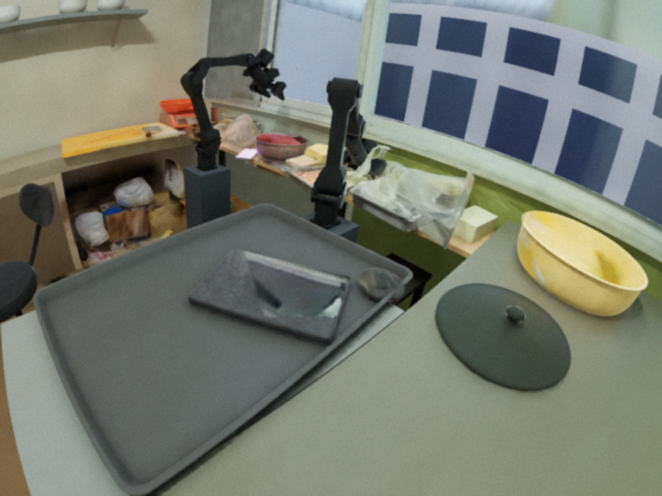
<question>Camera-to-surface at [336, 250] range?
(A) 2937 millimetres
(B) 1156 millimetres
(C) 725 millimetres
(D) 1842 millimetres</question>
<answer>(C)</answer>
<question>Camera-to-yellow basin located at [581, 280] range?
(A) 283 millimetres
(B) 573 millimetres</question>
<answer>(B)</answer>
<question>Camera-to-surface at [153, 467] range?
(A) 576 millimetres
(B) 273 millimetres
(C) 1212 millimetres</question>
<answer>(B)</answer>
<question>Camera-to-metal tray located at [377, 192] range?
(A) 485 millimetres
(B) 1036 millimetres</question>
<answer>(B)</answer>
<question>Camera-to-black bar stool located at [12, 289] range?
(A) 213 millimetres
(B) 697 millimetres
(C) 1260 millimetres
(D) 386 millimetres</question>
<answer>(B)</answer>
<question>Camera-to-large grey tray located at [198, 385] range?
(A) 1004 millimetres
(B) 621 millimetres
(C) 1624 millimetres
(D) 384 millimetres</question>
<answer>(D)</answer>
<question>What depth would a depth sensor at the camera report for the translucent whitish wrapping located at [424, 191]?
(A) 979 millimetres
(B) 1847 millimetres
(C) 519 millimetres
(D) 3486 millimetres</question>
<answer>(A)</answer>
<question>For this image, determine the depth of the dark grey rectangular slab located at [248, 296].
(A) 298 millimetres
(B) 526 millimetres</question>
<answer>(B)</answer>
